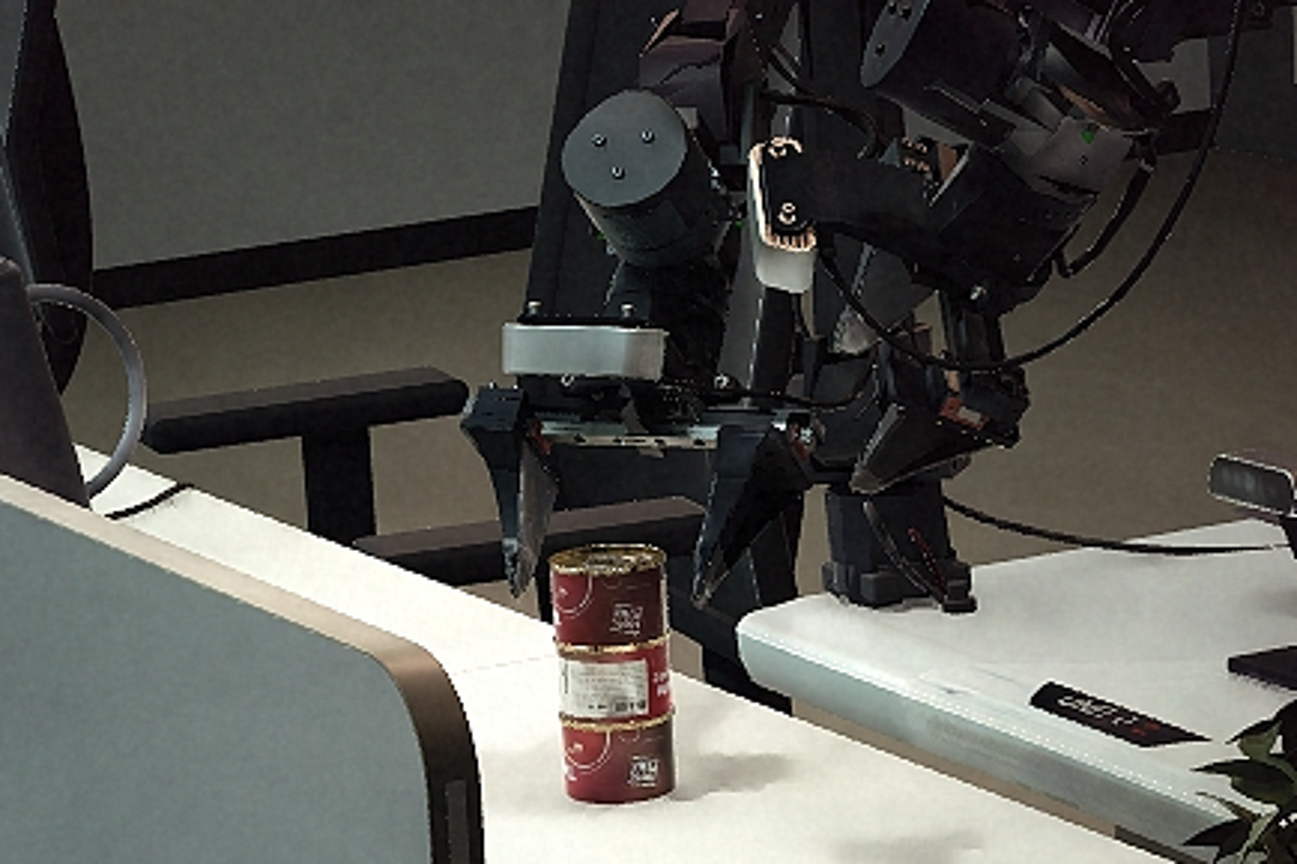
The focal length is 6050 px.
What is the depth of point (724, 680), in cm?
440.1
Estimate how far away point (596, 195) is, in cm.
277.8
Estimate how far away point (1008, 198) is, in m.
2.517
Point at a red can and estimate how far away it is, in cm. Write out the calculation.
Location: (596, 614)
Opposite edges: (553, 600), (668, 590)
Size in pixels = √((668 - 553)² + (600 - 590)²) = 115 px
Actual size ≈ 5.3 cm
Depth = focal length × actual size / size in pixels = 6050 × 5.3 / 115 = 278.8 cm
